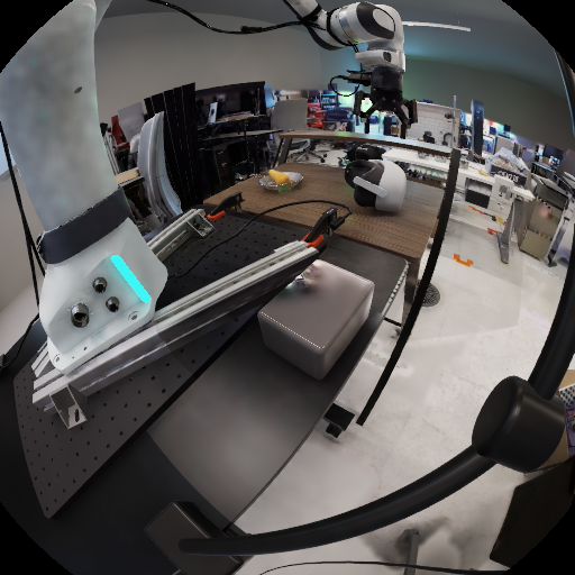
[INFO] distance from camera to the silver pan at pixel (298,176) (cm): 72.0
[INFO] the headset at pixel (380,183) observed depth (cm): 46.2
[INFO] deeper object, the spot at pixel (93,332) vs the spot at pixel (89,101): spot at pixel (93,332)
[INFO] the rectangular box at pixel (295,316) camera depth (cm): 23.8
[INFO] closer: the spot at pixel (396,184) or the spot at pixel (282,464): spot at pixel (282,464)
